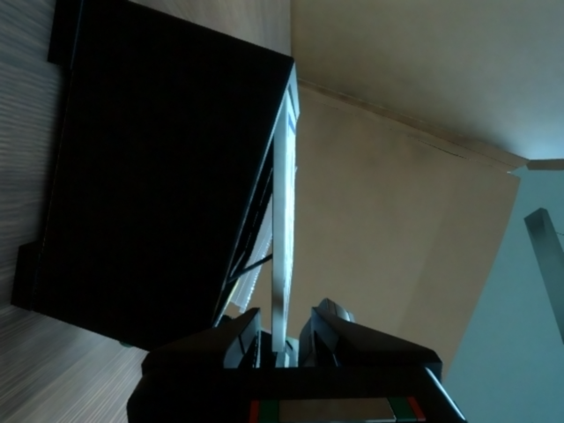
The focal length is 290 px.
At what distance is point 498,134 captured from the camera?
73.5 cm

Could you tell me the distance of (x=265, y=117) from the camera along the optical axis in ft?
0.357

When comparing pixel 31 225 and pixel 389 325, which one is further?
pixel 389 325

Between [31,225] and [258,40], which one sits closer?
[31,225]

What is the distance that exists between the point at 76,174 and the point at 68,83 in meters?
0.041

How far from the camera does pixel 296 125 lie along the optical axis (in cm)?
88.9

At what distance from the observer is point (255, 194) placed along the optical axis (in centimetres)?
24.0

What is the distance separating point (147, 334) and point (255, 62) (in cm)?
12.3

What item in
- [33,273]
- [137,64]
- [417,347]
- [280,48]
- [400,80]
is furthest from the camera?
[400,80]

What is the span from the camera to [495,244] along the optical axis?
87.8 centimetres

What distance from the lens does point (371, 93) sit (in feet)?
2.498

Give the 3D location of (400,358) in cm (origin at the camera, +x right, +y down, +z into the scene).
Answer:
(2.9, 3.6, 7.1)

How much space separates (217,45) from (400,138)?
880 millimetres

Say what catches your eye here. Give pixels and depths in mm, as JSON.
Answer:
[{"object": "tile", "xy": [283, 245], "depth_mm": 129}, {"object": "plinth", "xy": [183, 181], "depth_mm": 116}]

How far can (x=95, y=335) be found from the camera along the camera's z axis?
0.733ft

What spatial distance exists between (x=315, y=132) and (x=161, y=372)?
87.8 centimetres

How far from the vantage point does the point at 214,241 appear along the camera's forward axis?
0.393 feet

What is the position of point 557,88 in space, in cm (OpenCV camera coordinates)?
(44.8, -20.0, 47.2)
